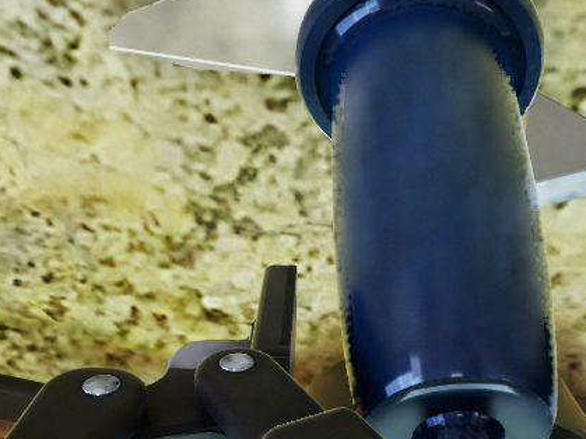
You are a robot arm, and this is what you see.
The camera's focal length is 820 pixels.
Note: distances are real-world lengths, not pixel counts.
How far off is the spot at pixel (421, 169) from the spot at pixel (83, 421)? 7.9 cm
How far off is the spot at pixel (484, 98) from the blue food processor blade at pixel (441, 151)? 2.3 cm
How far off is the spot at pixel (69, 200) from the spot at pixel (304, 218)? 7.7 cm
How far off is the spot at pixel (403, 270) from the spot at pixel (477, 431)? 3.0 cm
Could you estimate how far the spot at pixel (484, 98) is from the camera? 17.2 cm
